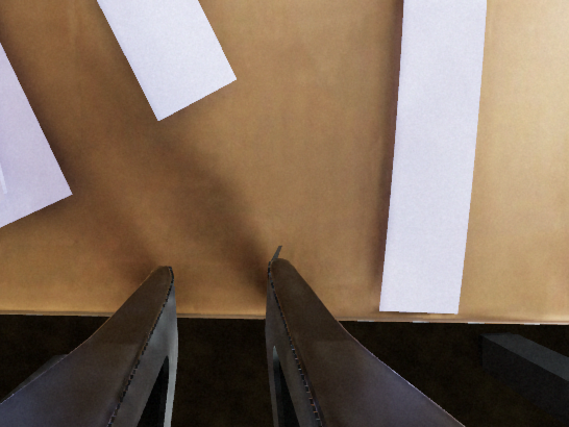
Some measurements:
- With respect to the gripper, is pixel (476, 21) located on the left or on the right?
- Right
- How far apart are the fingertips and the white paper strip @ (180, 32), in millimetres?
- 53 millimetres
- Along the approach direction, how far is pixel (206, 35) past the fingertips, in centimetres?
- 3.0 centimetres
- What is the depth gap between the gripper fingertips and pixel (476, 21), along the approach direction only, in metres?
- 0.031 metres
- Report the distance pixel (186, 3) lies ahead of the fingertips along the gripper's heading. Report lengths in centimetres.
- 3.4 centimetres
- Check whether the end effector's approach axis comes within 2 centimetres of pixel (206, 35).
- No
